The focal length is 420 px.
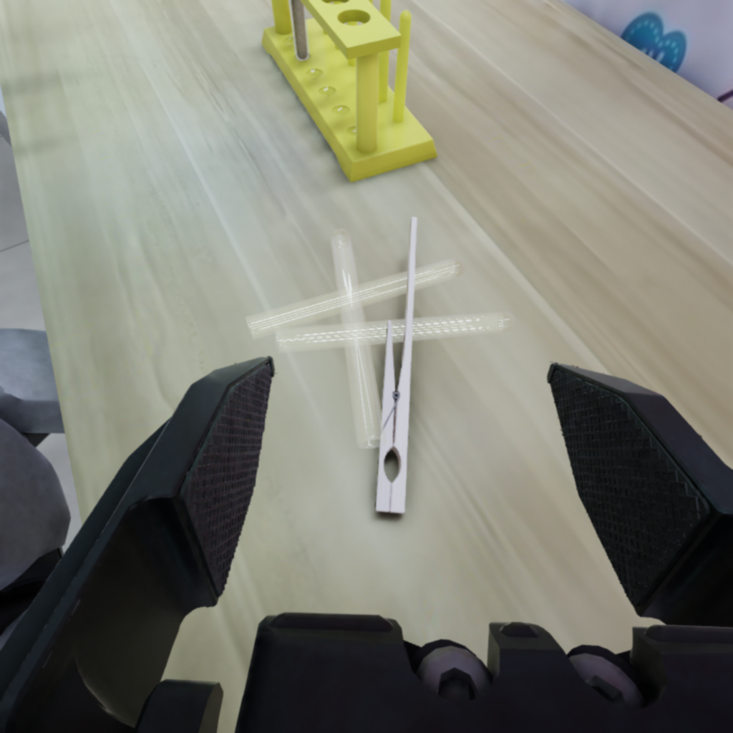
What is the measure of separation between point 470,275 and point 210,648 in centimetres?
26.1

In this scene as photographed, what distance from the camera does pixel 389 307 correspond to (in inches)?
10.97

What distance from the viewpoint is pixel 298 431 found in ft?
0.778

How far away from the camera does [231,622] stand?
194mm

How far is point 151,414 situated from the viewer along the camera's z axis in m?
0.242

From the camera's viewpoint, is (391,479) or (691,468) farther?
(391,479)

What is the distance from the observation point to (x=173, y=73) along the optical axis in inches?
16.13

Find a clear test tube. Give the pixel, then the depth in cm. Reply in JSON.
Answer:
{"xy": [366, 427], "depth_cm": 20.8}

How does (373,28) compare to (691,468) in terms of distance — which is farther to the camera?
(373,28)

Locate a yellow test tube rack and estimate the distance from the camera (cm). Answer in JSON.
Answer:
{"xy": [368, 132], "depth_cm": 31.5}

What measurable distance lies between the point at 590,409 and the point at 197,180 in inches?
13.74

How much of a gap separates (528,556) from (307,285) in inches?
8.21

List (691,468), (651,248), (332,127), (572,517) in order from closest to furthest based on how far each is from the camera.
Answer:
(691,468) < (572,517) < (651,248) < (332,127)

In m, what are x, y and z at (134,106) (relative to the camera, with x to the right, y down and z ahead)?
(-0.213, -0.240, 0.384)

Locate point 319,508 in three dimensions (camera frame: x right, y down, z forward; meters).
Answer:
(-0.024, 0.074, 0.218)

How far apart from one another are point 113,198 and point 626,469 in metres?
0.382

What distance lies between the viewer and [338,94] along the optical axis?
0.368 m

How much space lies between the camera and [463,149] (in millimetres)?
357

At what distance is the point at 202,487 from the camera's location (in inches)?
2.47
